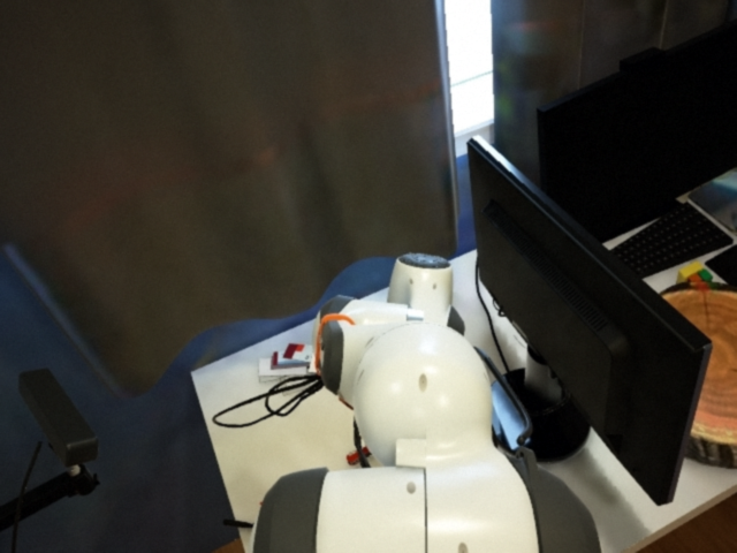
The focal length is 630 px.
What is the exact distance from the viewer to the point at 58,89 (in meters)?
0.907

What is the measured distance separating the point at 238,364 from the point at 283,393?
146 mm

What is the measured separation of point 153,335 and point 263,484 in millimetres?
335

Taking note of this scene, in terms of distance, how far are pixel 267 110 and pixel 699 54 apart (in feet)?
2.989

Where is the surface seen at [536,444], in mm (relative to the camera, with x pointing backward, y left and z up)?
(-1092, -290, -290)

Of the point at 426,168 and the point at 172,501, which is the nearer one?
the point at 426,168

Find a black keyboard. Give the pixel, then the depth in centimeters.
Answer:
[643, 248], 143.1 centimeters

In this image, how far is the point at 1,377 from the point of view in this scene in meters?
1.240

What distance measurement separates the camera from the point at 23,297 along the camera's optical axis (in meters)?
1.170

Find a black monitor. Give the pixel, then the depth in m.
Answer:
(599,307), 0.833 m

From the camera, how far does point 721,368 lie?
110.5cm

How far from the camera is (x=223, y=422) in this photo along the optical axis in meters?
1.258

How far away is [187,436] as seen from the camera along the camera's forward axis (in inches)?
60.50

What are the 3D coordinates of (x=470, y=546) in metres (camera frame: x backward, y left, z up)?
(-0.352, -0.057, -0.151)

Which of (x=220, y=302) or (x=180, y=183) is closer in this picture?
(x=180, y=183)

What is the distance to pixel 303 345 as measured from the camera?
137.0 cm

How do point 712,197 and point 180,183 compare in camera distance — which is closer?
point 180,183

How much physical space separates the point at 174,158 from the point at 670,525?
0.976 m

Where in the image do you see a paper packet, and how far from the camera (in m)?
(265, 363), 1.353 m

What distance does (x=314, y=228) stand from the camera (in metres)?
1.209
